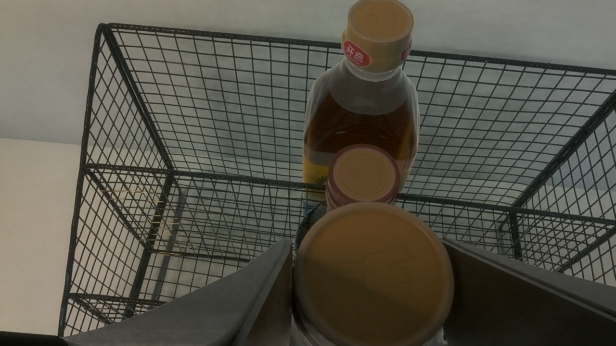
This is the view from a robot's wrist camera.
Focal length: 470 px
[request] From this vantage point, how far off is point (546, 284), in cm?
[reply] 6.4 centimetres
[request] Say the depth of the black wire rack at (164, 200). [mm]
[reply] 462 millimetres
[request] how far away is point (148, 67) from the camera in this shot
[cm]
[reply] 42.3 centimetres
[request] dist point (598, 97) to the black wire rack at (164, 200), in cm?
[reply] 40.8 centimetres
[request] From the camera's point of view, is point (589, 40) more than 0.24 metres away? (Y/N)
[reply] Y
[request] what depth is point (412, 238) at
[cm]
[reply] 9.8 centimetres
